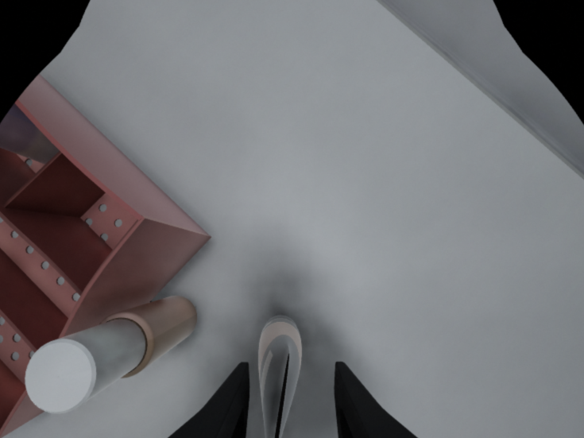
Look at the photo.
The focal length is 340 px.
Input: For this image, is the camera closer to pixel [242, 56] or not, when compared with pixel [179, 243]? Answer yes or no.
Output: No.
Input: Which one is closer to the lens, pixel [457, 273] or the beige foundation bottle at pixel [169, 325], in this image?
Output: The beige foundation bottle at pixel [169, 325].
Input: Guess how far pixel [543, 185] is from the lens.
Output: 24.8 cm.
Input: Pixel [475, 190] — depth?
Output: 24.7 cm.
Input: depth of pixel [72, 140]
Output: 15.7 cm.
